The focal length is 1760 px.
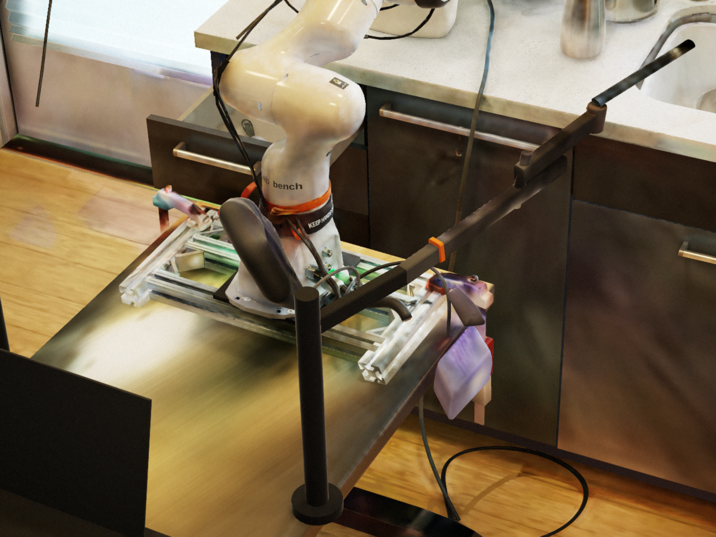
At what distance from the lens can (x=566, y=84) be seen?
3.214 meters

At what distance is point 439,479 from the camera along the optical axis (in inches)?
143.17

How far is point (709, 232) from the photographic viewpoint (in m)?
3.167

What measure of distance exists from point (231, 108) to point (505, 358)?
29.41 inches

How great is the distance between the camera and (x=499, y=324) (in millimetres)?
3509

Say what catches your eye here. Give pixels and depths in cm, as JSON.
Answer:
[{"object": "power cord", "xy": [490, 6], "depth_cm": 343.2}, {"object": "tall steel cup", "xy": [579, 34], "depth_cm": 324.7}]

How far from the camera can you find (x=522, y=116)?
125.24 inches

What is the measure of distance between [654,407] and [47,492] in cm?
144.8

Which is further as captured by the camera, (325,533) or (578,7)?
(325,533)

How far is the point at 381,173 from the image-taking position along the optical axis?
342.2 centimetres

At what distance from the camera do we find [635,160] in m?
3.152

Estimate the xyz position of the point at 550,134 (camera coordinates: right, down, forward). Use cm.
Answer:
(35.0, -24.4, 319.7)

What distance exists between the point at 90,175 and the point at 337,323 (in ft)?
7.905

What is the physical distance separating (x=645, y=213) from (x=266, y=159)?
76.6cm

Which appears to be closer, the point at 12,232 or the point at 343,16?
the point at 343,16

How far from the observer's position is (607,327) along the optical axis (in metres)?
3.392

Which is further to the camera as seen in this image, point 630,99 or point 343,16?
point 630,99

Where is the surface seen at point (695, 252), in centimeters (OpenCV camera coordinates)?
(60.9, -2.9, 317.1)
